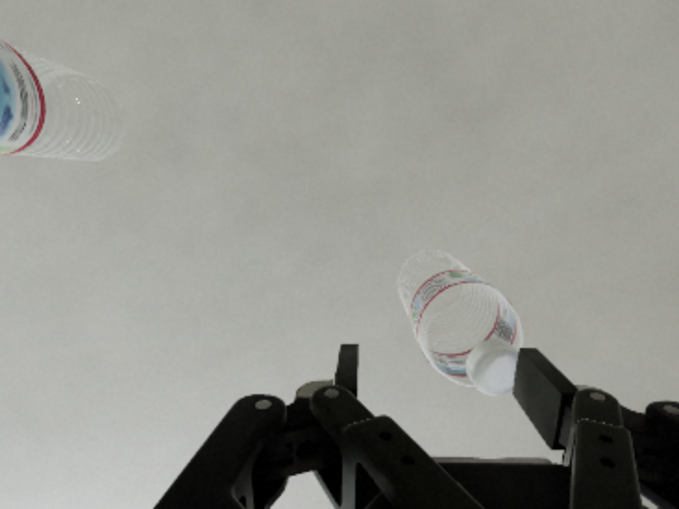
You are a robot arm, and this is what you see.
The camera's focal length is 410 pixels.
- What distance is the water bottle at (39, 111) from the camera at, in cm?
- ~27.0 centimeters
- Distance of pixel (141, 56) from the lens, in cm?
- ~36.4 centimeters
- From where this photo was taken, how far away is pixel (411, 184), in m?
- ~0.371 meters
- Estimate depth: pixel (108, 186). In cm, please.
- ~38.1 centimeters
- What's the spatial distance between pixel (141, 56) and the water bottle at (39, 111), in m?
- ~0.119 meters
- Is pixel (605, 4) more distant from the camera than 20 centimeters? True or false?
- true
